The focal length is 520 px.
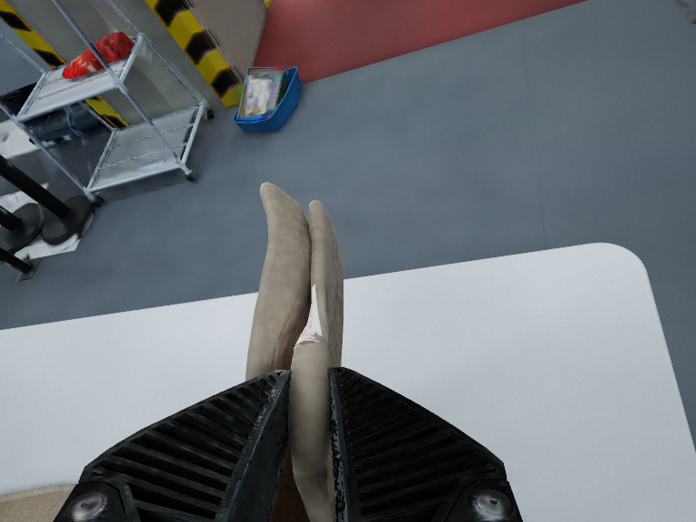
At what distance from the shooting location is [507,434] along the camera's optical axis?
0.43 m

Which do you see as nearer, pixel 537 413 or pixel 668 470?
pixel 668 470

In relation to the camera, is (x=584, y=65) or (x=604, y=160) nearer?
(x=604, y=160)

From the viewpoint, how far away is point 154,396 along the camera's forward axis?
1.991 feet

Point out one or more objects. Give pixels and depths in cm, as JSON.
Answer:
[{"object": "rack", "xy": [87, 41], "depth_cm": 174.8}]

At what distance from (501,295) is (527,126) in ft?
4.25

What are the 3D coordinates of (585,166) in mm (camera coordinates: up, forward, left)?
(270, 1479, -677)

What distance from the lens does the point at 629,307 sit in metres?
0.45

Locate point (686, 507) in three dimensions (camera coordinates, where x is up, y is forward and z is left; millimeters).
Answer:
(-173, 365, -238)

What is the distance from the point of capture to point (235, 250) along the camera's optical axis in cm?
186.5

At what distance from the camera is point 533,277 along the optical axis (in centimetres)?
50.0

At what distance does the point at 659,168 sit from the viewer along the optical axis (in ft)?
4.55

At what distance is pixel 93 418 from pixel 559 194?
128.8 cm

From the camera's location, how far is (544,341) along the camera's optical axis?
0.46 metres

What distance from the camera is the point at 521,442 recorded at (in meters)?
0.43

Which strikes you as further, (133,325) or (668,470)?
(133,325)

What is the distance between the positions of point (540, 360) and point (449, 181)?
49.06 inches

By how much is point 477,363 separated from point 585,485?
12.8 centimetres
